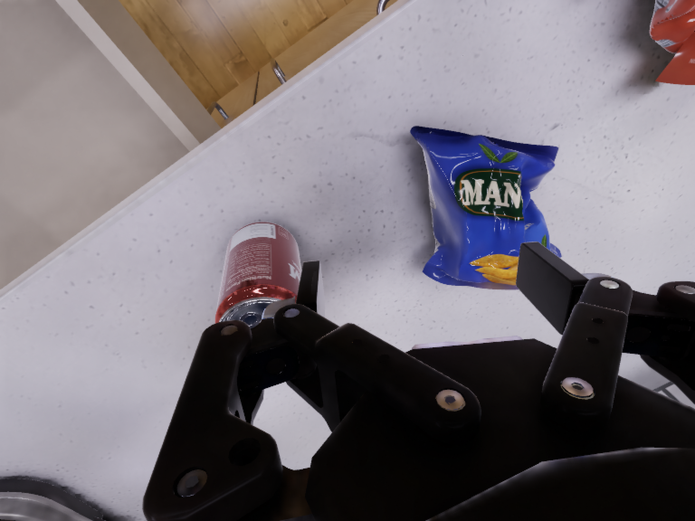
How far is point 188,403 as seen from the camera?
84mm

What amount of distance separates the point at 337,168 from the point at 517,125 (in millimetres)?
149

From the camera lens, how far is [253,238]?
0.889ft

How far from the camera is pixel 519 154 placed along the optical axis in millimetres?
257

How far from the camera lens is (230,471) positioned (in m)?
0.068

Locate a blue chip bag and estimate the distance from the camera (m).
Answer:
(466, 184), 0.264 m

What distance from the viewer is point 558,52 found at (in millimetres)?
275

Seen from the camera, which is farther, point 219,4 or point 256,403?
point 219,4

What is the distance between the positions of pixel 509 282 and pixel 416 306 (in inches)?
4.44

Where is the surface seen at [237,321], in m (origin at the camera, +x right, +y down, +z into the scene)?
(-0.033, 0.018, 0.113)

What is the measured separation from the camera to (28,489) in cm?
40.0

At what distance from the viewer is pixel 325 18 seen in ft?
3.157

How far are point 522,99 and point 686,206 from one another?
236 mm

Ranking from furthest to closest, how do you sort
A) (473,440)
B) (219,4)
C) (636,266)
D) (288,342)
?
(219,4) > (636,266) > (288,342) > (473,440)

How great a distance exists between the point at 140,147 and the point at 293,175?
0.748 feet

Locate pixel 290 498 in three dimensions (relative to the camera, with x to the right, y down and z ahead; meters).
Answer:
(-0.011, 0.045, 0.071)

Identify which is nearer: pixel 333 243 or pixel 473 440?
pixel 473 440

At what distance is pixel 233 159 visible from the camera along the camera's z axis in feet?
0.898
